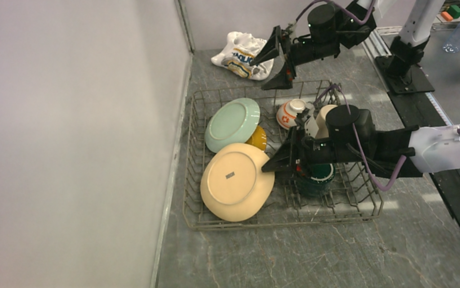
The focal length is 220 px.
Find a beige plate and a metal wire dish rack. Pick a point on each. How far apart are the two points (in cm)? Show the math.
Beige plate: pixel (236, 186), depth: about 53.7 cm
Metal wire dish rack: pixel (192, 119), depth: about 67.6 cm
Difference in the image plane: about 21.8 cm
Depth difference = 67.6 - 53.7 = 13.9 cm
Straight-line distance = sqrt(difference in the image plane^2 + depth difference^2) = sqrt(21.8^2 + 13.9^2) = 25.9 cm
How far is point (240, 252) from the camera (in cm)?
54.1
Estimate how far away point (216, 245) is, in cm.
55.4
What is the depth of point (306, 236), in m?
0.547
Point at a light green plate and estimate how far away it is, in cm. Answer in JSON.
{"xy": [228, 130], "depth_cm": 64.8}
